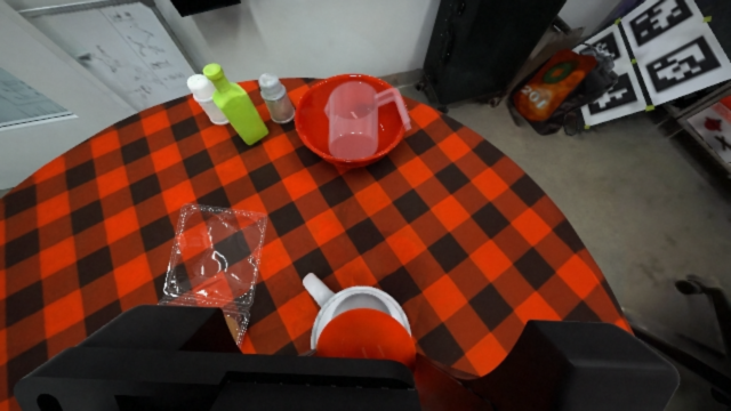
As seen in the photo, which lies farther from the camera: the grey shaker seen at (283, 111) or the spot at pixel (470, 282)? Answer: The grey shaker seen at (283, 111)
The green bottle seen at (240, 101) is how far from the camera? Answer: 312 millimeters
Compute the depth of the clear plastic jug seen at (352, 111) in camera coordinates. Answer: 307 millimeters
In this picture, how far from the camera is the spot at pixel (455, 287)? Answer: 295 millimeters
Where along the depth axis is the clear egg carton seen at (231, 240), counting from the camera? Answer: 301 millimeters
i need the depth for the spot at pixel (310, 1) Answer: 937 millimeters
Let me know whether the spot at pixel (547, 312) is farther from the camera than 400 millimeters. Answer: No
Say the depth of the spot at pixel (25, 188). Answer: 347 millimeters
